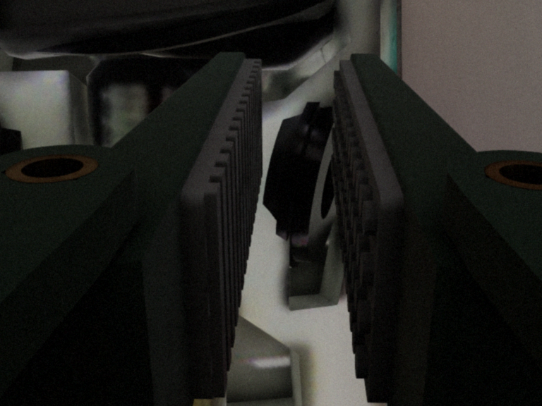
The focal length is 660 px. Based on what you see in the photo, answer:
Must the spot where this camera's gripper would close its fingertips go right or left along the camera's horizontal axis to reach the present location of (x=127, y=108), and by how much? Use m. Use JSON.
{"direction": "left", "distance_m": 0.033}

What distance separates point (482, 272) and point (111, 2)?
0.109m

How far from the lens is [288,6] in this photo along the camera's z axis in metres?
0.127

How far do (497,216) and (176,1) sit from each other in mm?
103

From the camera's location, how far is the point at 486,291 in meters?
0.037

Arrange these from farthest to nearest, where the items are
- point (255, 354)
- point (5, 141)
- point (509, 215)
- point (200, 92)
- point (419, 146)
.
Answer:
point (255, 354)
point (5, 141)
point (200, 92)
point (419, 146)
point (509, 215)

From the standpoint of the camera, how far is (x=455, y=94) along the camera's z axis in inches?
7.04

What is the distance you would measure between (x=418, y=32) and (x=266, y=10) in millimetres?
67

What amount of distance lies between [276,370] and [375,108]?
10.2 centimetres

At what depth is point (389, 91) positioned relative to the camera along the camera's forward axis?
88 millimetres

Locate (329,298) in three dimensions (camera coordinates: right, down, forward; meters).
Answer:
(0.013, 0.021, 0.146)

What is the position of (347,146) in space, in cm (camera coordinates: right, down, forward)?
(0.9, -0.7, 8.0)

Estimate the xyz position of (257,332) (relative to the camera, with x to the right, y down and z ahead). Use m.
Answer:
(-0.003, 0.033, 0.165)

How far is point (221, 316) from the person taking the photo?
61mm

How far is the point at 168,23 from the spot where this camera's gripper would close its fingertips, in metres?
0.034

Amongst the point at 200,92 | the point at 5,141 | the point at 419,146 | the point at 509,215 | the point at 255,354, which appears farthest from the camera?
the point at 255,354

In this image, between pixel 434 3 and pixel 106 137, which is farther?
pixel 434 3

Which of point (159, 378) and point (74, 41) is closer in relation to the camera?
point (159, 378)

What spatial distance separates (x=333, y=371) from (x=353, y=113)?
0.066 metres

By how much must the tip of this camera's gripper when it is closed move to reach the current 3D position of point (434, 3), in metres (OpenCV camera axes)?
(0.040, -0.040, 0.061)

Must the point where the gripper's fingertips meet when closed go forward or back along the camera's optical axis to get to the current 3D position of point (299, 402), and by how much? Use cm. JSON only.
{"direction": "forward", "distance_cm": 2.1}

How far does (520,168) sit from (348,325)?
3.59 inches

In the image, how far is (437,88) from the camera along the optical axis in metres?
0.179

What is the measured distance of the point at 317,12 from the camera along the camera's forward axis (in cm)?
13.7

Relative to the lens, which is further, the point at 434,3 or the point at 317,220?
the point at 434,3

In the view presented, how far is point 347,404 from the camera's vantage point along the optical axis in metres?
0.133

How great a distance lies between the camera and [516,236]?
0.113 ft
